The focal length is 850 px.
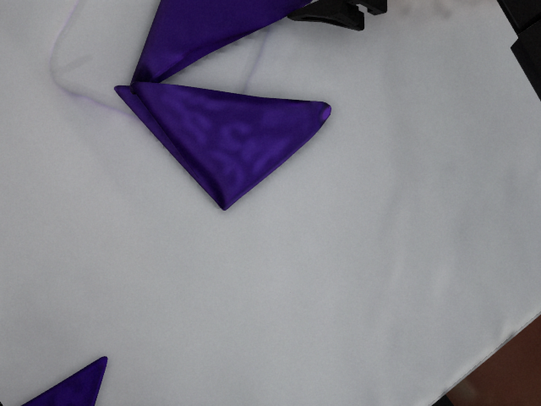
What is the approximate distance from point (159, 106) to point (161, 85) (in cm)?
2.2

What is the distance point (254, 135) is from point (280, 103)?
44 millimetres

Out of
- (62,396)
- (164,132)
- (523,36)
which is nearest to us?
(523,36)

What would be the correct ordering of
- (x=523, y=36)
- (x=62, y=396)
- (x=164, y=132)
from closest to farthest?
(x=523, y=36), (x=62, y=396), (x=164, y=132)

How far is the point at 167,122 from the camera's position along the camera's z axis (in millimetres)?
877

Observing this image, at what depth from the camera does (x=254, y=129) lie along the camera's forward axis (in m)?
0.896

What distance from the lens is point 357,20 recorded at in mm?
877

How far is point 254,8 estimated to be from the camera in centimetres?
91.0

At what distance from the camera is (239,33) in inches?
35.75

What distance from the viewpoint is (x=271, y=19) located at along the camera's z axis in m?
0.913

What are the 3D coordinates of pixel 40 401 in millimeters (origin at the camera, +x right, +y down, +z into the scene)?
(-222, 192, 819)

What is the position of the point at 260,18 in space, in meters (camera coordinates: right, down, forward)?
(-0.010, -0.199, 0.912)

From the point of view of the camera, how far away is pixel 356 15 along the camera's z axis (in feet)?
2.876

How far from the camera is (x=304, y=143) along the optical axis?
35.74 inches

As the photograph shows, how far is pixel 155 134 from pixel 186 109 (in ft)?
0.139

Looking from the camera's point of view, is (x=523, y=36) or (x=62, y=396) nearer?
(x=523, y=36)

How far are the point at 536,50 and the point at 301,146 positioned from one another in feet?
0.958

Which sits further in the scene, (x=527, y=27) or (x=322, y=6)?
(x=322, y=6)

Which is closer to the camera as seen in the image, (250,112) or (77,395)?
(77,395)

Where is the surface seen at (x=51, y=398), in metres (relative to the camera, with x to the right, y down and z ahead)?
(-0.213, 0.190, 0.821)

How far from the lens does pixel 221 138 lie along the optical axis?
88.8 centimetres

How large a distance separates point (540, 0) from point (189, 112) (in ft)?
1.196
